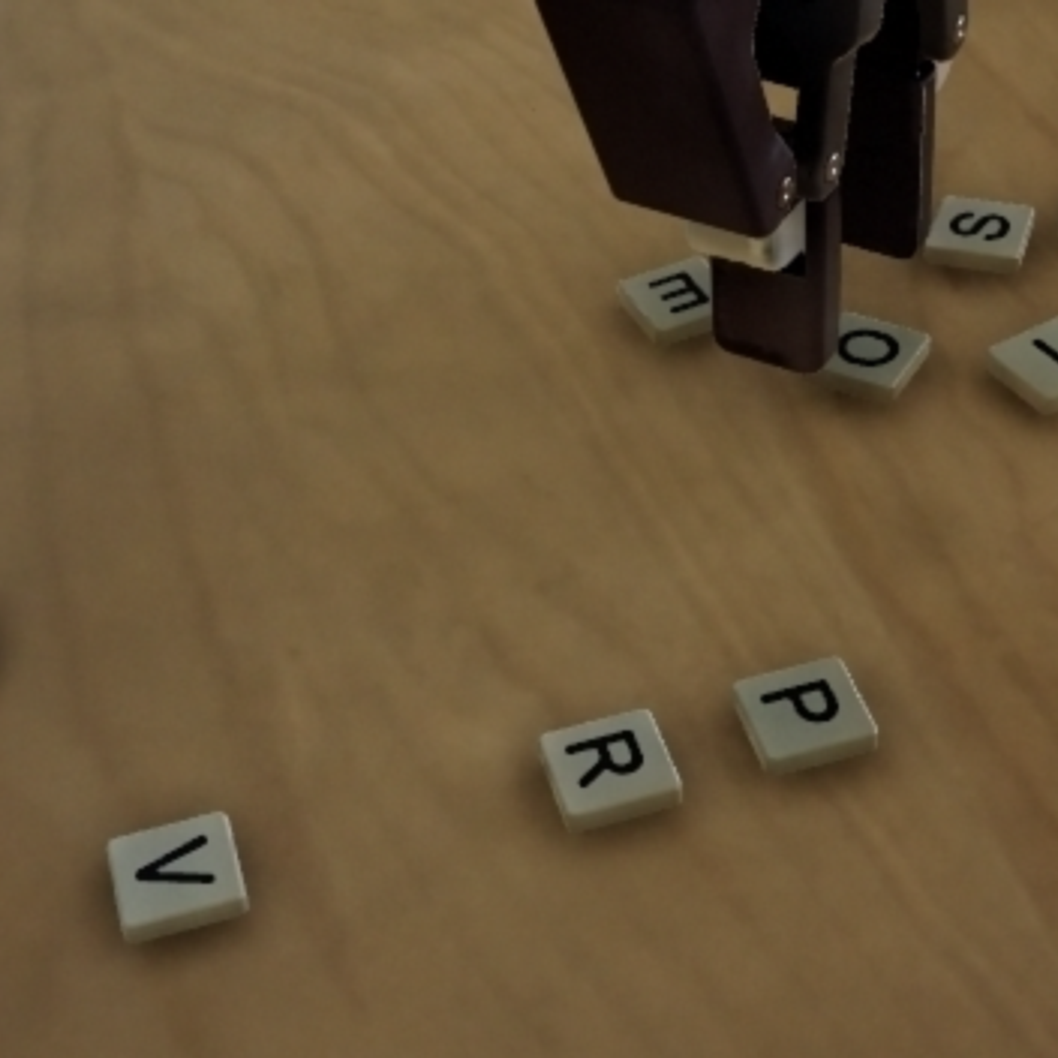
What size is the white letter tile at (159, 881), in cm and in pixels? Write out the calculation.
Real span ≈ 1.8 cm
Opposite edges: (114, 893), (236, 862)
Span in the image = √((236 - 114)² + (893 - 862)²) = 126 px
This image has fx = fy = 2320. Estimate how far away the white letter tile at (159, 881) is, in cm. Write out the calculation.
Depth = focal length · real span / span in the image = 2320 · 1.8 / 126 = 33.1 cm
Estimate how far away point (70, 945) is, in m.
0.34
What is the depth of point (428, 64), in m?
0.52
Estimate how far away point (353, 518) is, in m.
0.41
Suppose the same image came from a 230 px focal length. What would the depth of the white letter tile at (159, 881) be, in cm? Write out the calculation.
Depth = focal length · real span / span in the image = 230 · 1.8 / 126 = 3.3 cm
